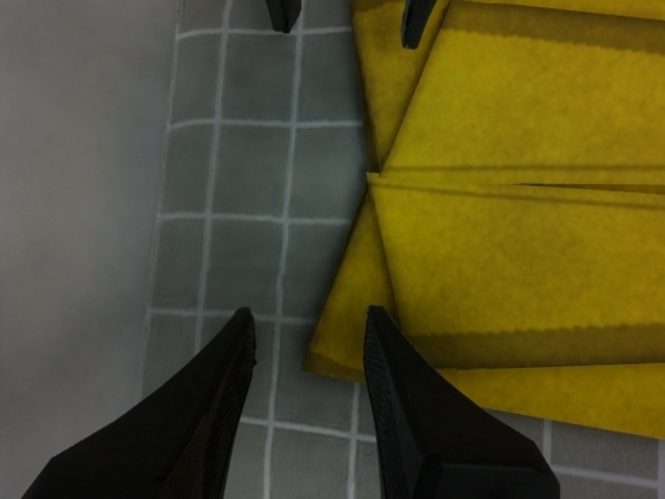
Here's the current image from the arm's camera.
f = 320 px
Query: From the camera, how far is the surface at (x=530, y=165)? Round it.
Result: About 0.12 m.
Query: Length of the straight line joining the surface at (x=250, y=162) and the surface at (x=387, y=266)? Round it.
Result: About 0.08 m.
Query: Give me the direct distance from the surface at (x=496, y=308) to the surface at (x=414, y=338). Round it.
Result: About 0.03 m.
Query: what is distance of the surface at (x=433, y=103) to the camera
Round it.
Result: About 0.13 m.
